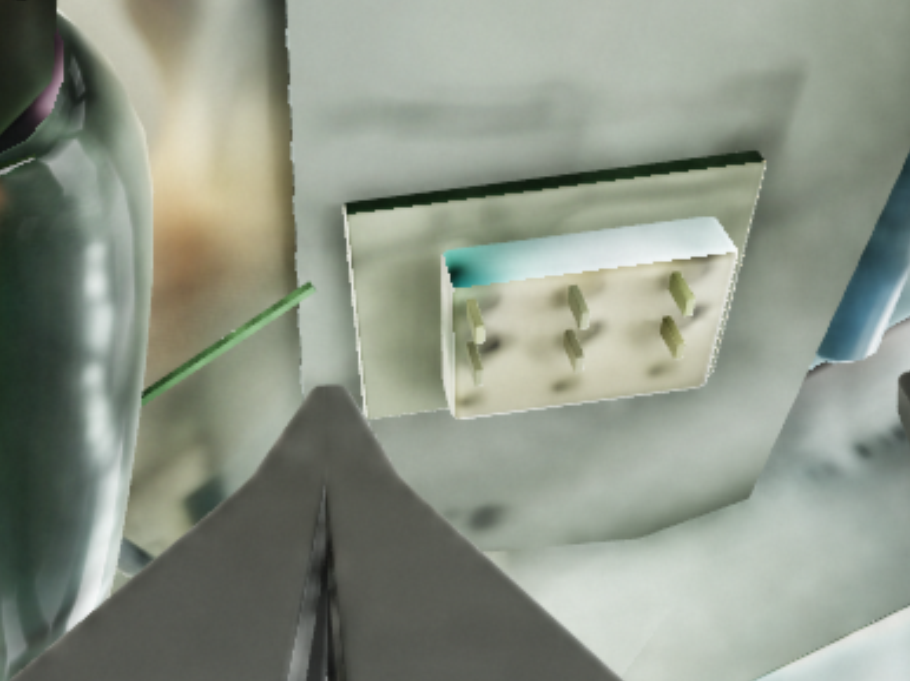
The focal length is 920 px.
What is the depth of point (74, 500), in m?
0.13
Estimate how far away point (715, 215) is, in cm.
16.1
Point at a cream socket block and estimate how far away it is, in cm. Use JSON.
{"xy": [595, 293], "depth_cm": 15.5}
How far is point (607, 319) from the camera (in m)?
0.16
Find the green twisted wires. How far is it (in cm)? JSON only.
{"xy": [300, 293], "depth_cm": 15.2}
